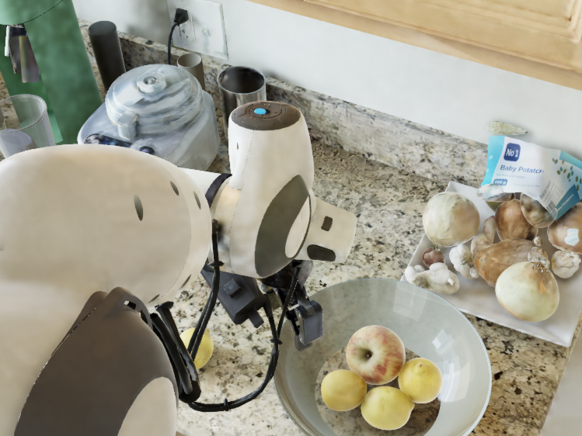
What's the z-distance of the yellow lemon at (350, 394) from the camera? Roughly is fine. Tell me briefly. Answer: Somewhere near 101 cm.
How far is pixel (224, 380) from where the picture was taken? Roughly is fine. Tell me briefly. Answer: Maybe 110 cm.
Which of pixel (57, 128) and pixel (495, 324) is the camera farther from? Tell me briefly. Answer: Pixel (57, 128).
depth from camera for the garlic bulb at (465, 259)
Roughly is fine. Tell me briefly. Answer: 119 cm.
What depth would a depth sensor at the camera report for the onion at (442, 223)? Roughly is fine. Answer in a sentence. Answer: It's roughly 120 cm from the lens.
